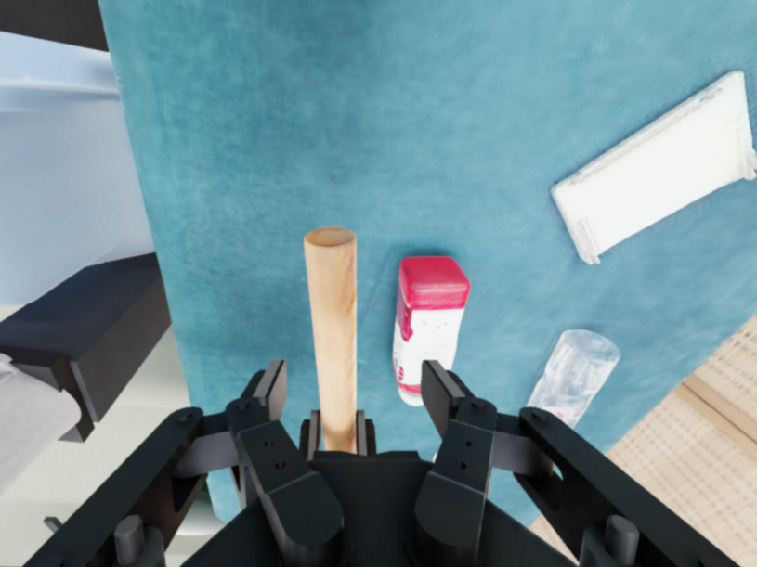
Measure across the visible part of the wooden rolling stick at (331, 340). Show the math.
Actual span ≈ 2.5 cm
Edges: (313, 340), (356, 340)
Apparent span = 356 − 313 = 43 px
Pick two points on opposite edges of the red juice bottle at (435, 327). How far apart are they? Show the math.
Actual span ≈ 6.6 cm
Edges: (395, 324), (458, 329)
Apparent span = √((458 − 395)² + (329 − 324)²) = 63 px
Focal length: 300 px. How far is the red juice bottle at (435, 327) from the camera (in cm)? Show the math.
Depth = focal length × actual span ÷ apparent span = 300 × 6.6 ÷ 63 = 31.4 cm
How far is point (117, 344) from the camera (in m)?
0.492
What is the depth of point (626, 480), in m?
0.076
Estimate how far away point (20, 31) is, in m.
0.271
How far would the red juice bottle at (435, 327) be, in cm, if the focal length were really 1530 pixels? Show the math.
Depth = focal length × actual span ÷ apparent span = 1530 × 6.6 ÷ 63 = 160.3 cm
